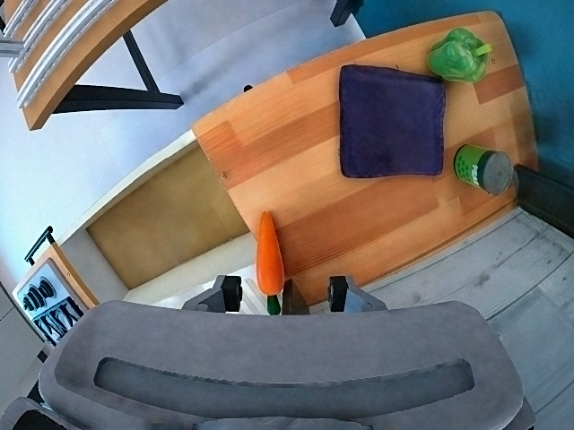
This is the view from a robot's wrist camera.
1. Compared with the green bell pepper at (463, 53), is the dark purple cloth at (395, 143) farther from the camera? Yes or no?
yes
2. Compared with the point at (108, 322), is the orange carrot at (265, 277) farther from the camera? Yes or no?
yes
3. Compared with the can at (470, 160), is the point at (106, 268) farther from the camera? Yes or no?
yes
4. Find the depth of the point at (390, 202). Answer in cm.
24.4
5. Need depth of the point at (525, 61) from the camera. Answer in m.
0.165
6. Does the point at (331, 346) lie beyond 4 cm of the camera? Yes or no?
yes
